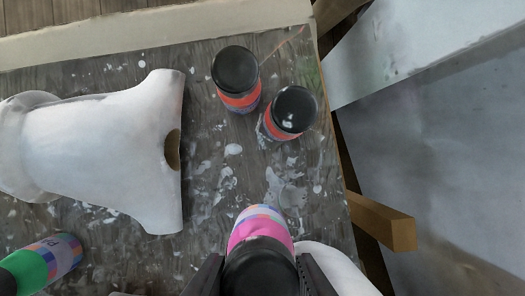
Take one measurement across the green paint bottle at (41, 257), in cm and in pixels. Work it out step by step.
Actual span ≈ 3.9 cm
Opposite edges: (33, 243), (54, 280)
Span in the image = √((54 − 33)² + (280 − 243)²) = 43 px
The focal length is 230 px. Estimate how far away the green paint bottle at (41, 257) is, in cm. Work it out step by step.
Depth = focal length × actual span ÷ span in the image = 230 × 3.9 ÷ 43 = 20.9 cm
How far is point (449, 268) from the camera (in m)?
0.599
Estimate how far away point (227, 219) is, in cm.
24.6
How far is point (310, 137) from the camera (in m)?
0.250
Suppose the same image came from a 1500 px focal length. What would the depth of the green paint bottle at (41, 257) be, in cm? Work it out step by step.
Depth = focal length × actual span ÷ span in the image = 1500 × 3.9 ÷ 43 = 136.0 cm
